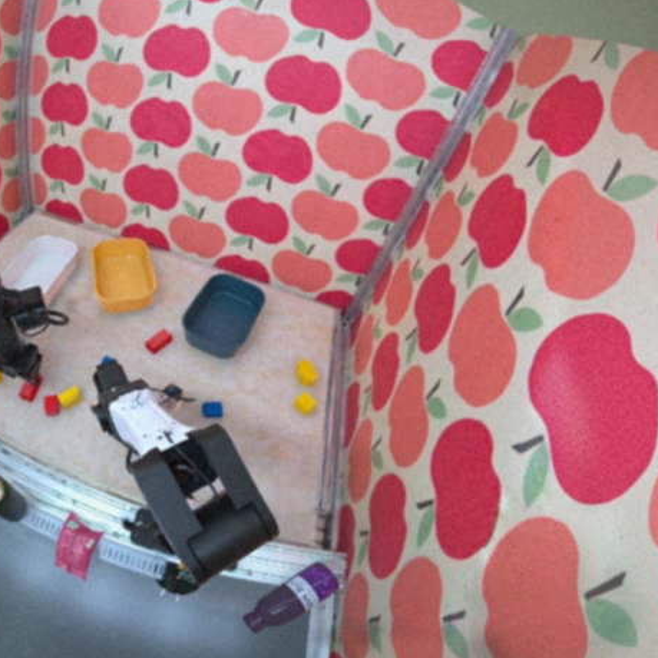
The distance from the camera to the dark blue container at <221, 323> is 935 millimetres.
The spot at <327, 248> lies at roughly 1040 millimetres from the camera.
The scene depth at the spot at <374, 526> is 577 millimetres.
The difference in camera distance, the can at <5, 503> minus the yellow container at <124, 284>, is -511 millimetres.
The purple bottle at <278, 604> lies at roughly 490 millimetres from the camera.
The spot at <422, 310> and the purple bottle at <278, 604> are 599 millimetres apart.
